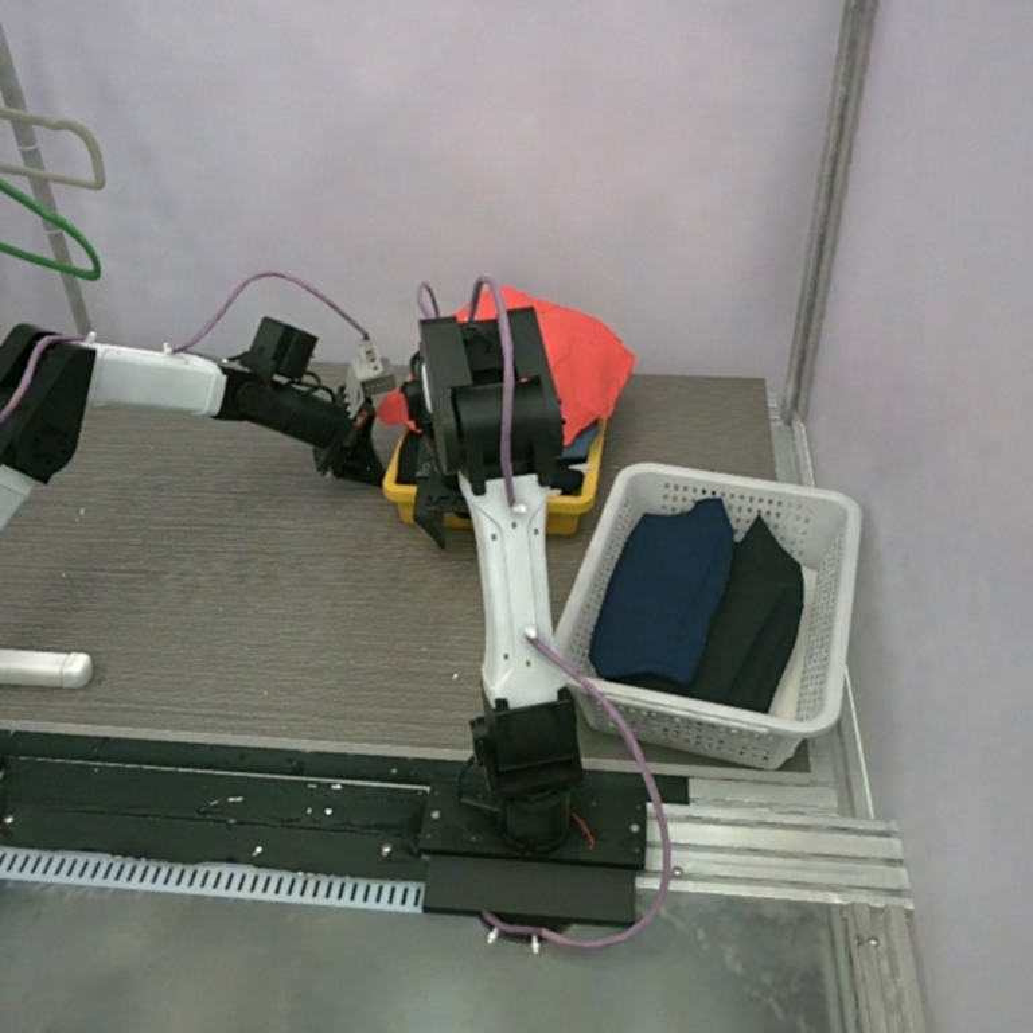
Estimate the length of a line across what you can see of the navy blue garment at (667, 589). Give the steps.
Physical size ≈ 11.6 cm
Edges: (611, 571), (716, 606)
Size in pixels = √((716 − 611)² + (606 − 571)²) = 111 px
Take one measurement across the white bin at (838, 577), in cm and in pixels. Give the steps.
Physical size ≈ 26.5 cm
Edges: (570, 594), (848, 637)
Size in pixels = √((848 − 570)² + (637 − 594)²) = 281 px
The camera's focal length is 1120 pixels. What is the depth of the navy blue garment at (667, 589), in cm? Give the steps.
Depth = focal length × physical size ÷ size in pixels = 1120 × 11.6 ÷ 111 = 117.0 cm
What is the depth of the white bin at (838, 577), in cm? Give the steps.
Depth = focal length × physical size ÷ size in pixels = 1120 × 26.5 ÷ 281 = 105.6 cm
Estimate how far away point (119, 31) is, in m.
1.381
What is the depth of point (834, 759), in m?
1.117
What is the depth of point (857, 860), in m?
0.983
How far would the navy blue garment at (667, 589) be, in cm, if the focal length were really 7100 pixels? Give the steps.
Depth = focal length × physical size ÷ size in pixels = 7100 × 11.6 ÷ 111 = 742.0 cm
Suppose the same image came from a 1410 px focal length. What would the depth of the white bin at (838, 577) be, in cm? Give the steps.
Depth = focal length × physical size ÷ size in pixels = 1410 × 26.5 ÷ 281 = 133.0 cm
